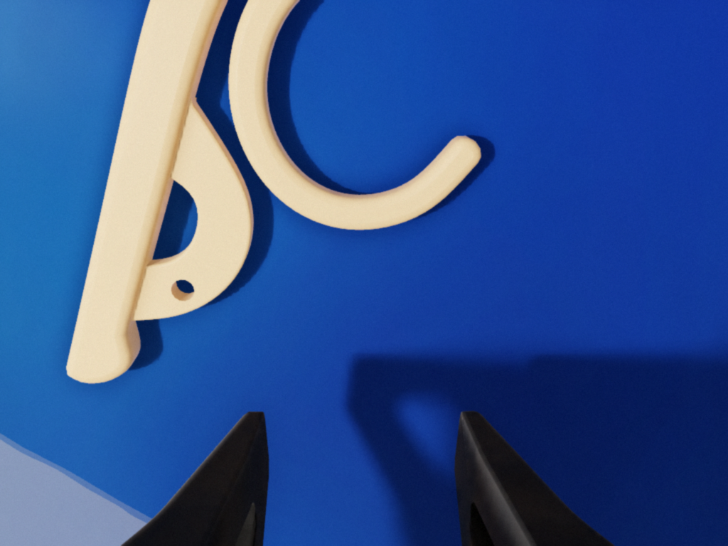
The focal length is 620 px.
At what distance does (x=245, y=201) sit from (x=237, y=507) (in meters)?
0.057

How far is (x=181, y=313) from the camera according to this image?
125 mm

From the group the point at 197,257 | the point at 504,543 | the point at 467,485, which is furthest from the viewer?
the point at 197,257

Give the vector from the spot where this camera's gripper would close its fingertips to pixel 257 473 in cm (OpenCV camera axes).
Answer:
(-1.7, 0.3, -1.1)

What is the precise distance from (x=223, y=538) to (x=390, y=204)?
6.6cm

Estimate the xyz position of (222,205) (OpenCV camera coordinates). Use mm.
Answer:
(-27, -13, 118)

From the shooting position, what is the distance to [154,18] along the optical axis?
105 mm

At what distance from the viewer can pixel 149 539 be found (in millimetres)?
69

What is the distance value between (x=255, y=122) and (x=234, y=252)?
2.5 centimetres

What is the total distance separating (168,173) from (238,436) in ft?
0.166

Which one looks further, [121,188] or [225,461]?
[121,188]

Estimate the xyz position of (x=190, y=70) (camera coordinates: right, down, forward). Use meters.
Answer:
(-0.030, -0.035, 0.108)

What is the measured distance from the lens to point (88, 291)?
120 millimetres

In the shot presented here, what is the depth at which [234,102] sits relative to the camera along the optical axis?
0.111 meters

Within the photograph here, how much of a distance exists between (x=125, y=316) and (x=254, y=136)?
44mm

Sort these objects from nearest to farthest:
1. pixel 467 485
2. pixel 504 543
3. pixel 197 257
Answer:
pixel 504 543
pixel 467 485
pixel 197 257

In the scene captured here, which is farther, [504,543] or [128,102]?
[128,102]

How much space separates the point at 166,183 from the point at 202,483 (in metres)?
0.058

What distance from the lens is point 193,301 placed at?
0.124 metres

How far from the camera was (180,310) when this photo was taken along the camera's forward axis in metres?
0.125

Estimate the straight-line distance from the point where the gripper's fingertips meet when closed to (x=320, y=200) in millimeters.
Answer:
44

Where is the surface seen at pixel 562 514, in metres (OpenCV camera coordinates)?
(0.024, 0.029, 0.074)

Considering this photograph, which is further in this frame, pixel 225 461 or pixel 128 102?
pixel 128 102

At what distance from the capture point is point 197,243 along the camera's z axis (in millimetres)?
120

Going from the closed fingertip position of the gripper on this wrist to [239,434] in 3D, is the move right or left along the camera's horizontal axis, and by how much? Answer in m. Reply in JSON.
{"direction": "left", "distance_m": 0.019}

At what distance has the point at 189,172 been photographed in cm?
11.6
